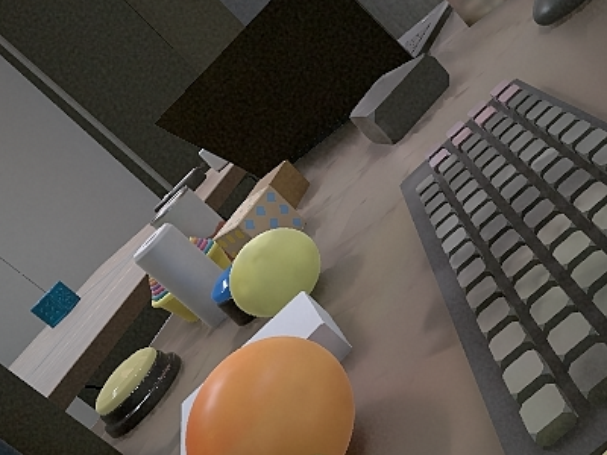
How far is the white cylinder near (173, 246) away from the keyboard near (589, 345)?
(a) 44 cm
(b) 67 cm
(a) 44 cm
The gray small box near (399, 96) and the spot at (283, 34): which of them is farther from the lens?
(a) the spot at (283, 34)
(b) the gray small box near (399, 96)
(a) the spot at (283, 34)
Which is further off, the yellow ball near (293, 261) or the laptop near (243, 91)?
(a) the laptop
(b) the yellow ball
(a) the laptop
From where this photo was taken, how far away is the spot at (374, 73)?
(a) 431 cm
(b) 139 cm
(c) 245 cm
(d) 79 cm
(d) 79 cm
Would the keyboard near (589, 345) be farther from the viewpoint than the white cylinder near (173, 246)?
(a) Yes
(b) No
(b) No
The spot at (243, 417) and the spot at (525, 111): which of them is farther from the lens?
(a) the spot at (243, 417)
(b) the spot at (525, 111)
(b) the spot at (525, 111)
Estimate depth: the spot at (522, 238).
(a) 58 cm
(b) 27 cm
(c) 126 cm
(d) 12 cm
(b) 27 cm
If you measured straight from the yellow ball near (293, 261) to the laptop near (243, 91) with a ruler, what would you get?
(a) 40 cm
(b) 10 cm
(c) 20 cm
(a) 40 cm
